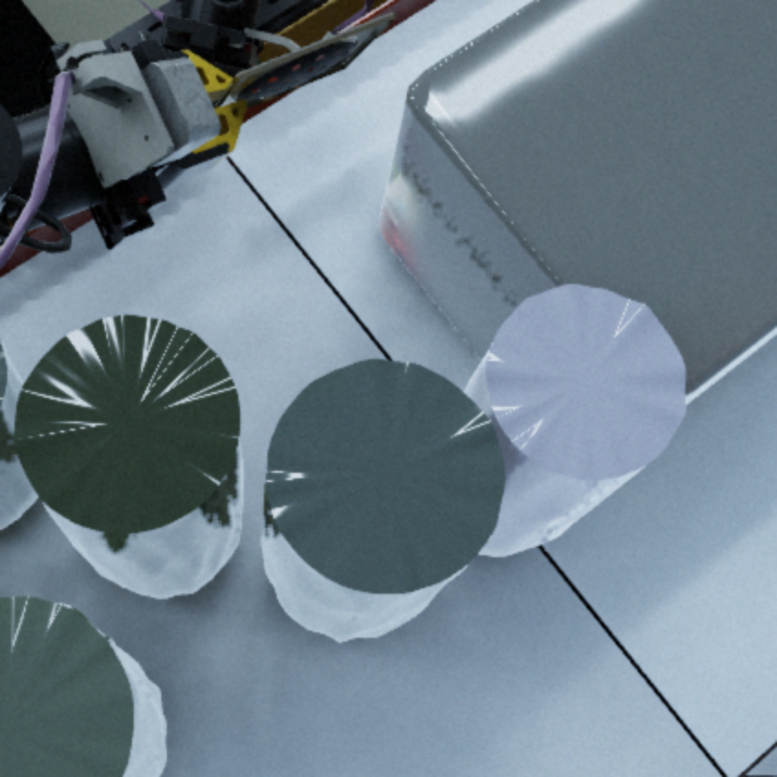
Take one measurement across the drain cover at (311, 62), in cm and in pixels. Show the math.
Actual size ≈ 10.4 cm
Edge pixels: (216, 101), (379, 35)
Size in pixels = sqrt((379 - 216)^2 + (101 - 35)^2) = 176 px
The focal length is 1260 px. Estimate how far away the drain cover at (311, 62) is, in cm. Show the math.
Depth = focal length * actual size / size in pixels = 1260 * 10.4 / 176 = 74.5 cm
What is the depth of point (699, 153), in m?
0.65
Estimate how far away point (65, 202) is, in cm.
65.4
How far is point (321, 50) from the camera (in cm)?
69.8
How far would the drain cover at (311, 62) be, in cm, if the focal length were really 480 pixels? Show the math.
Depth = focal length * actual size / size in pixels = 480 * 10.4 / 176 = 28.4 cm
